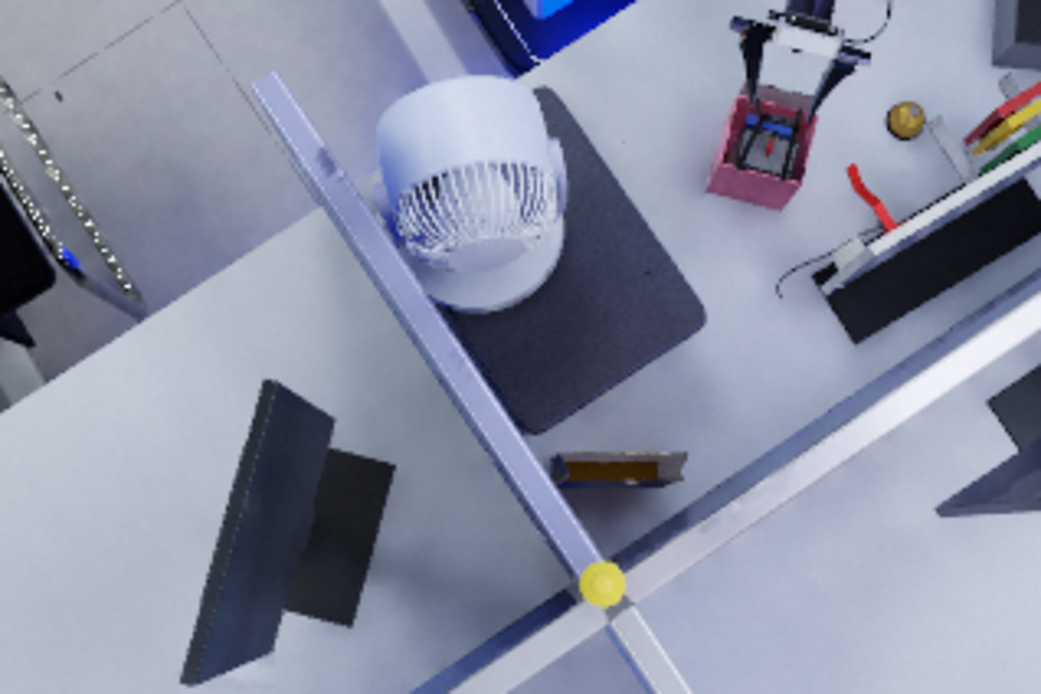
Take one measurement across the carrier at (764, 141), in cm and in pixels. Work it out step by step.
Physical span ~ 13.3 cm
Opposite edges: (749, 202), (774, 104)
Apparent span = sqrt((774 - 749)**2 + (202 - 104)**2) = 101 px
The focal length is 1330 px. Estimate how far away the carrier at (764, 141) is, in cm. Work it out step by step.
Depth = focal length * physical span / apparent span = 1330 * 13.3 / 101 = 175.1 cm
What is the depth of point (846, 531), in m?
1.752
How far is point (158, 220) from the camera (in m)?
2.529
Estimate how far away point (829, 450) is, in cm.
129.8
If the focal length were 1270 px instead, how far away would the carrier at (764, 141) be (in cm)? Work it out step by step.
Depth = focal length * physical span / apparent span = 1270 * 13.3 / 101 = 167.2 cm
